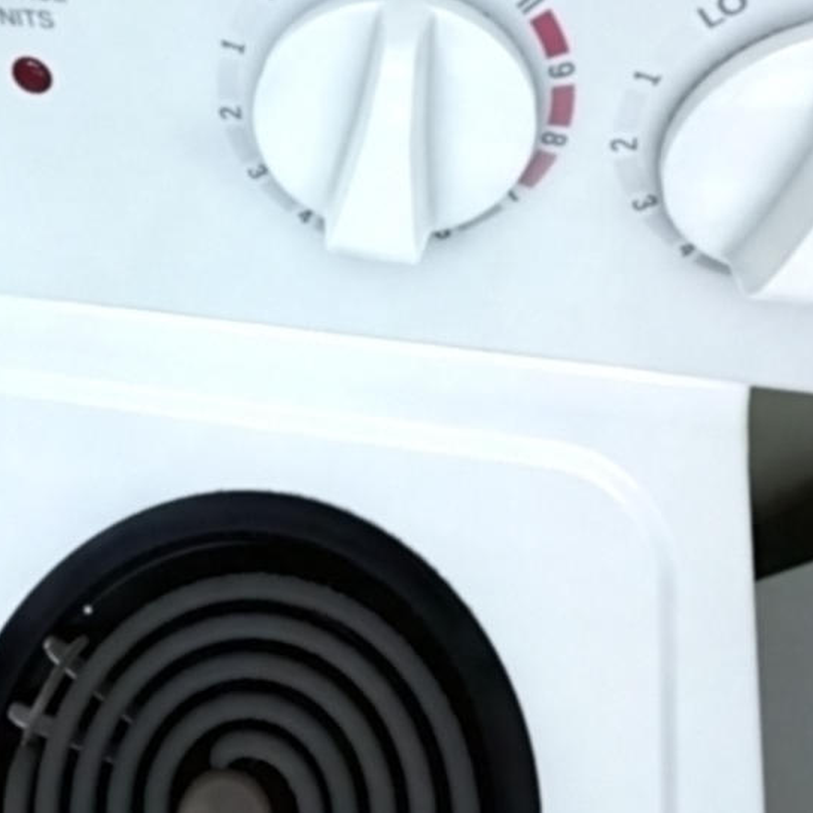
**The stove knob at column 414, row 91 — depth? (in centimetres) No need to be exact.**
14

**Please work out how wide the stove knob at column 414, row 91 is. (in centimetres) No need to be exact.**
5

